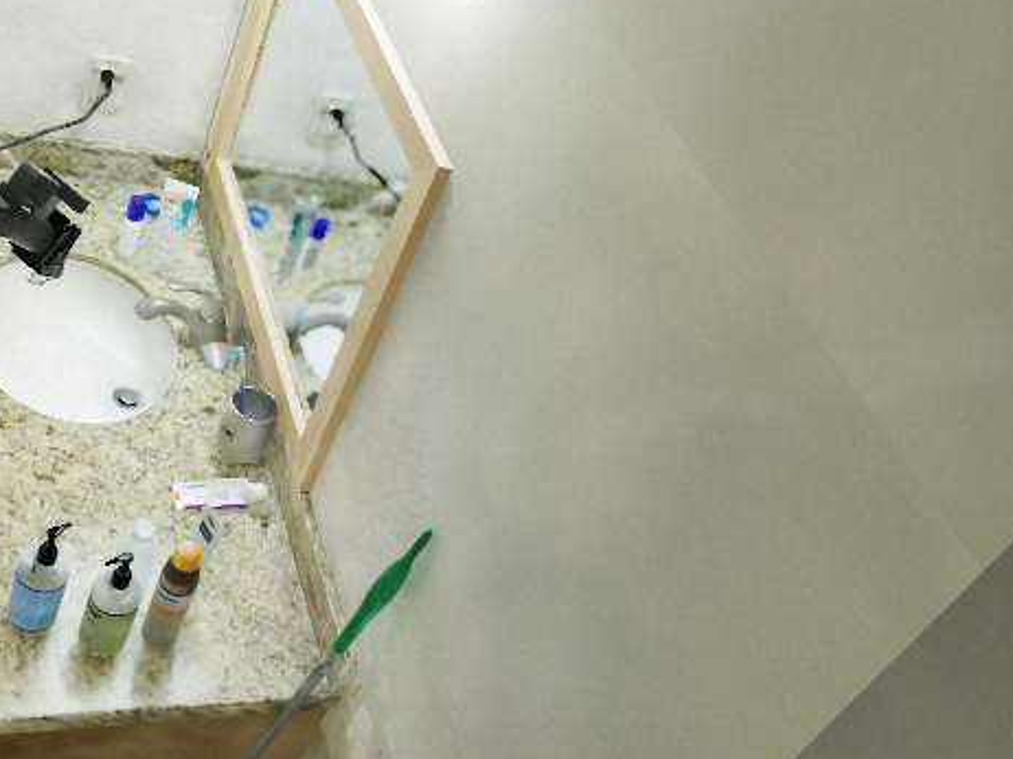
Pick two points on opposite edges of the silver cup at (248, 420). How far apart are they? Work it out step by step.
True size ≈ 12.2 cm
Opposite edges: (235, 460), (259, 388)
Size in the image = √((259 - 235)² + (460 - 388)²) = 76 px
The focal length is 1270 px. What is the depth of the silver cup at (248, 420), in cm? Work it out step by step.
Depth = focal length × true size / size in the image = 1270 × 12.2 / 76 = 203.9 cm
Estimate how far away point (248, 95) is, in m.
2.321
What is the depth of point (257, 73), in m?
2.283
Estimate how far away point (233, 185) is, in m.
2.376
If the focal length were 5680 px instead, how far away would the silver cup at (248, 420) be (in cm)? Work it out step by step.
Depth = focal length × true size / size in the image = 5680 × 12.2 / 76 = 911.8 cm
